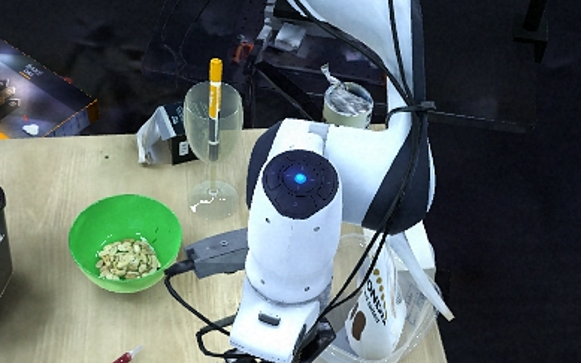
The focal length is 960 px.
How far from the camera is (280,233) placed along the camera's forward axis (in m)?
0.86

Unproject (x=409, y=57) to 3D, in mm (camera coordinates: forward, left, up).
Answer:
(985, -121, 126)

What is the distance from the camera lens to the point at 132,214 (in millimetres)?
1392

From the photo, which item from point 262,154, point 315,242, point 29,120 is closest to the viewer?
point 315,242

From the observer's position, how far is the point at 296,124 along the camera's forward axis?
95.8cm

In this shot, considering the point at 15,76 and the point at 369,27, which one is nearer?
the point at 369,27

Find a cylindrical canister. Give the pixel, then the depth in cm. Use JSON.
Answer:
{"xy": [356, 106], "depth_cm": 134.5}

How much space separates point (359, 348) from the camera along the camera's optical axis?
1271 millimetres

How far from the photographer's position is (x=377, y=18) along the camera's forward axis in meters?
0.99

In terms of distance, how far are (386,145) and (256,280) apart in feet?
0.60

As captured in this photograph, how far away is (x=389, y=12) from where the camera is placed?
0.99 metres

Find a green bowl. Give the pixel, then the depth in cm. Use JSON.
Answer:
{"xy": [168, 232], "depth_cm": 137.6}

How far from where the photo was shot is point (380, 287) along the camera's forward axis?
1.20m

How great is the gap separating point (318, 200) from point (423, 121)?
172mm

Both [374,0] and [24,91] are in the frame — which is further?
[24,91]

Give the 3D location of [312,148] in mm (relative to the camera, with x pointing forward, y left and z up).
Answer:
(907, -21, 31)

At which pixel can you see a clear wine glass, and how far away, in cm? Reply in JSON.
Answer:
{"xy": [206, 145], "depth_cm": 132.5}

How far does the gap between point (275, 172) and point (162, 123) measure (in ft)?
2.15

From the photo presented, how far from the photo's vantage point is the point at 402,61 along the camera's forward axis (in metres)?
0.98

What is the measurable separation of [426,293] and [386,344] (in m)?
0.08

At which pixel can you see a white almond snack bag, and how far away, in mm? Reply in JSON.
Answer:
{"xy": [368, 315], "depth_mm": 1247}
